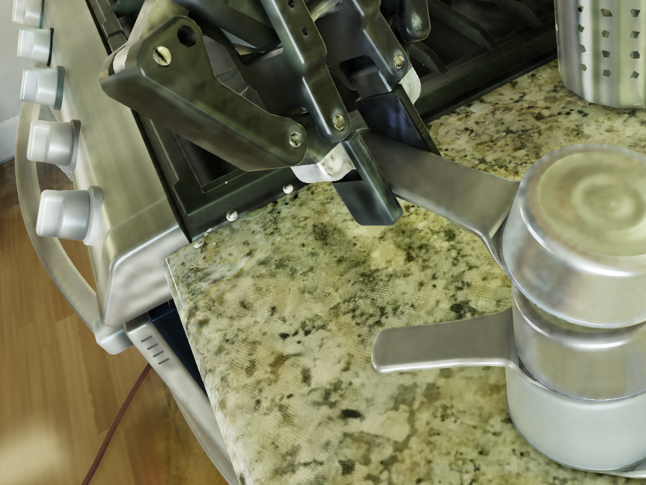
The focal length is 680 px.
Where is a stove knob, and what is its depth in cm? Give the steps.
Position in the image: (62, 215)
Endpoints: (61, 238), (66, 190)
Apparent size = sqrt((66 - 61)^2 + (238 - 190)^2) = 48 px
Physical size: about 3.9 cm
Distance = focal length * physical size / apparent size = 680 * 3.9 / 48 = 55.2 cm
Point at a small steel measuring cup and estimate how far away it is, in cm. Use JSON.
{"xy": [567, 255], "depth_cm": 19.7}
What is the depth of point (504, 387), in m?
0.352
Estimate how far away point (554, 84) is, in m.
0.532
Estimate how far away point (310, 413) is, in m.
0.369
